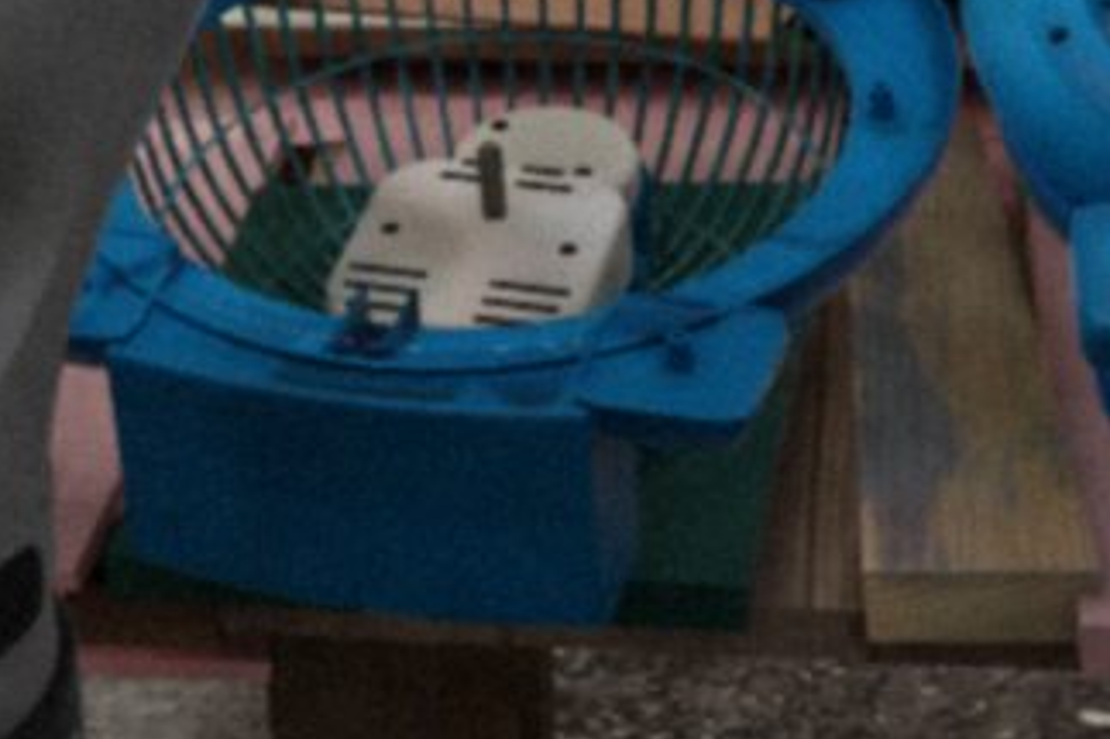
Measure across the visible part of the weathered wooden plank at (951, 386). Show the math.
Actual span ≈ 6.0 cm
Opposite edges: (855, 393), (1047, 381)
Span in pixels = √((1047 - 855)² + (393 - 381)²) = 192 px
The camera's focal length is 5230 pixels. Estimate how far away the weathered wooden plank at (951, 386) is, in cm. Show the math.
Distance = focal length · actual span / span in pixels = 5230 · 6.0 / 192 = 163.4 cm
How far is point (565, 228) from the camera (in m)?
1.645
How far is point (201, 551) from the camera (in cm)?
158.1
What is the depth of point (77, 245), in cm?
125.7
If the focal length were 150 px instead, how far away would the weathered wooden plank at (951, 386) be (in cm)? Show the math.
Distance = focal length · actual span / span in pixels = 150 · 6.0 / 192 = 4.7 cm
